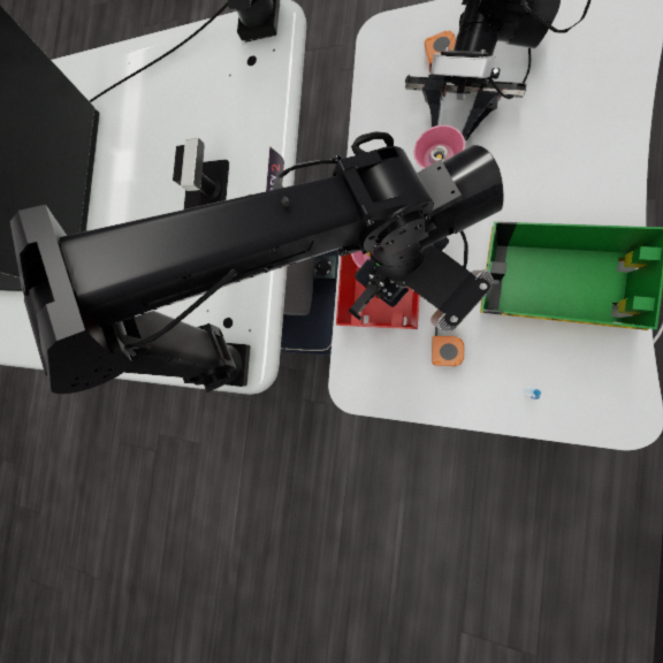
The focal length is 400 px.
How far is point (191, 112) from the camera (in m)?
0.75
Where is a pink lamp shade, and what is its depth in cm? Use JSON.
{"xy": [427, 138], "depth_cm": 59.8}
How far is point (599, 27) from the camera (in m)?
0.60
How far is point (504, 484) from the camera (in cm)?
116.5
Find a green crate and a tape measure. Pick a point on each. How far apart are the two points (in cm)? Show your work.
Green crate: at (585, 272), depth ≈ 56.1 cm
Tape measure: at (452, 351), depth ≈ 61.1 cm
Offset across the image ≈ 19.9 cm
Depth offset = 61.1 - 56.1 = 5.0 cm
Distance = √(offset across the image² + depth offset²) = √(19.9² + 5.0²) = 20.5 cm
